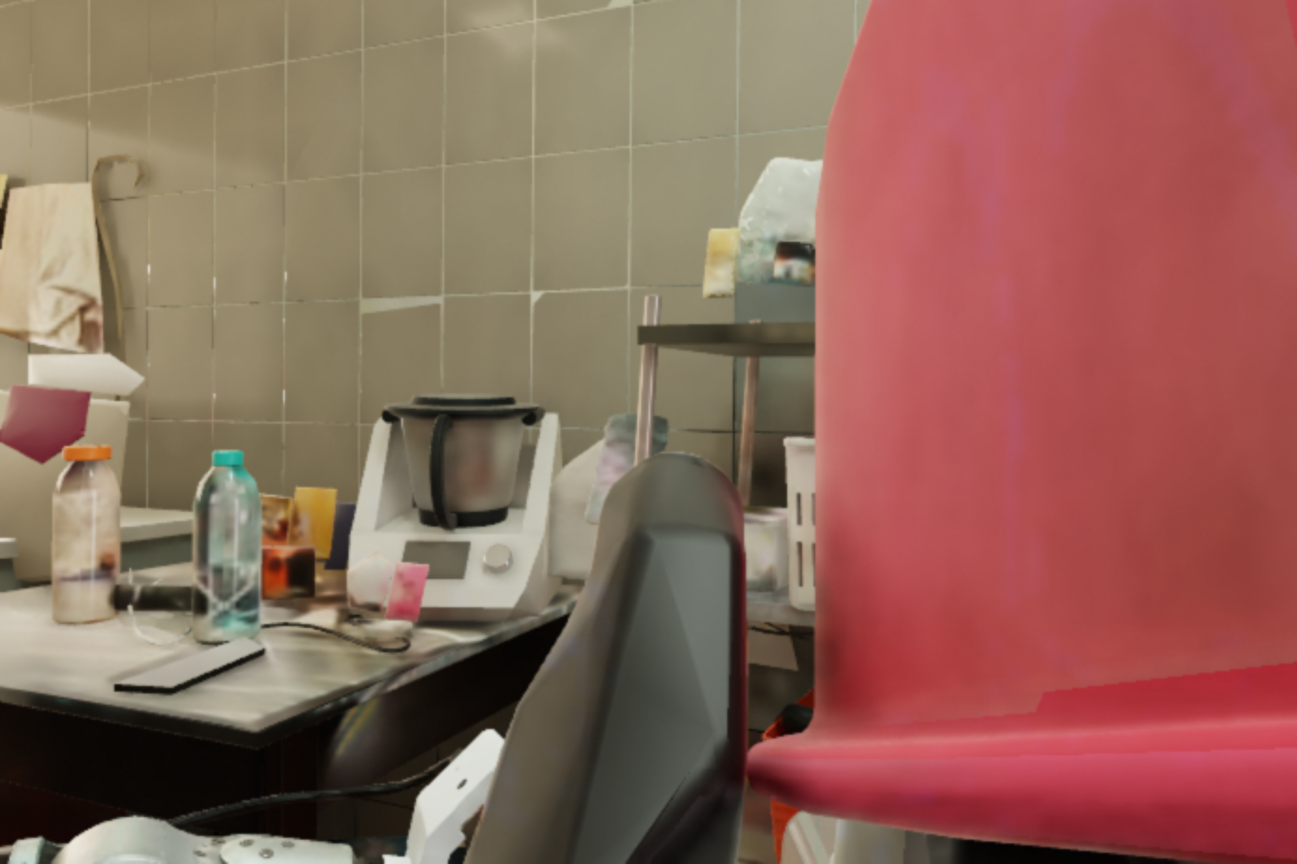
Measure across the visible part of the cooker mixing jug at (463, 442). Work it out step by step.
True size ≈ 21.3 cm
Edge pixels: (463, 394), (463, 528)
Size in the image = 528 - 394 = 134 px
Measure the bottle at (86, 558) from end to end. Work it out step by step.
True size ≈ 25.5 cm
Edge pixels: (86, 446), (86, 623)
Size in the image = 623 - 446 = 177 px
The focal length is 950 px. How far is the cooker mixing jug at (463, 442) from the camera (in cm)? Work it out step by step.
Distance from the camera = focal length × true size / size in the image = 950 × 21.3 / 134 = 151.0 cm
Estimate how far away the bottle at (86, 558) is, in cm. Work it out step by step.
Distance from the camera = focal length × true size / size in the image = 950 × 25.5 / 177 = 136.9 cm
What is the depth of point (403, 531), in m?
1.49
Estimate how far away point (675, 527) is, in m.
0.07
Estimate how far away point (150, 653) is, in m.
1.23
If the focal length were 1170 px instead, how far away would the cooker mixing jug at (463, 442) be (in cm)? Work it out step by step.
Distance from the camera = focal length × true size / size in the image = 1170 × 21.3 / 134 = 186.0 cm
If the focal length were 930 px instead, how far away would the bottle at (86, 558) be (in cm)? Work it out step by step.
Distance from the camera = focal length × true size / size in the image = 930 × 25.5 / 177 = 134.0 cm
